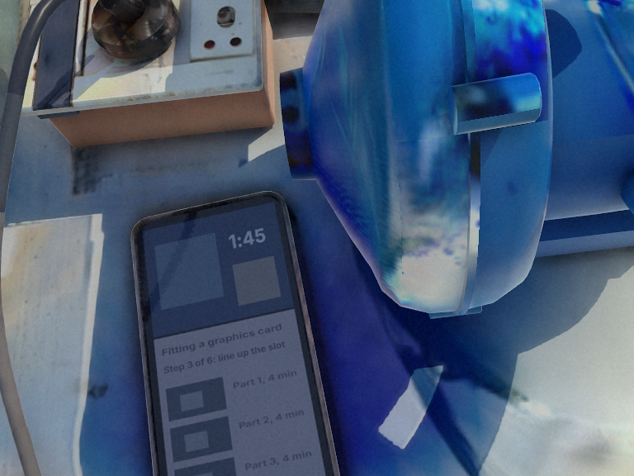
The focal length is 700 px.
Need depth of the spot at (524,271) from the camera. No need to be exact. 23 centimeters
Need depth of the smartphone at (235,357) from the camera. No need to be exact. 30 centimeters
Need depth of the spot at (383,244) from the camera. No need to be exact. 22 centimeters
